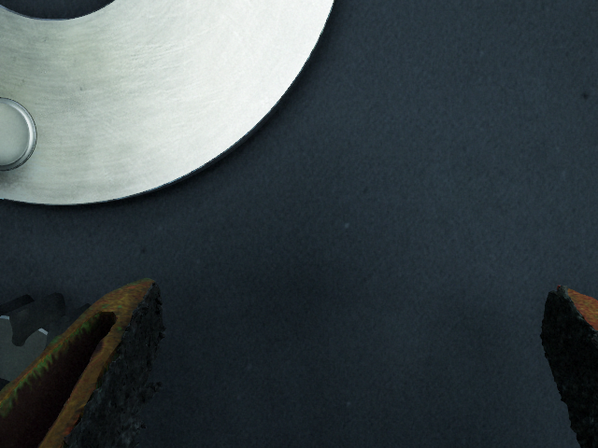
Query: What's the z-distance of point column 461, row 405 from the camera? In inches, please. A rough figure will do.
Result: Approximately 6 in
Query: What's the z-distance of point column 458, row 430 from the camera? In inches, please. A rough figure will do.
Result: Approximately 6 in
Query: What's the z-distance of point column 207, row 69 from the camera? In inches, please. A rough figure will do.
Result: Approximately 5 in
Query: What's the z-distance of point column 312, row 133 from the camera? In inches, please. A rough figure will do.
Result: Approximately 6 in
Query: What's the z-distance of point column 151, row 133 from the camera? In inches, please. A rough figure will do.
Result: Approximately 5 in
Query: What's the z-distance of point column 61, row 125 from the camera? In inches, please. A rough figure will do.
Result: Approximately 5 in
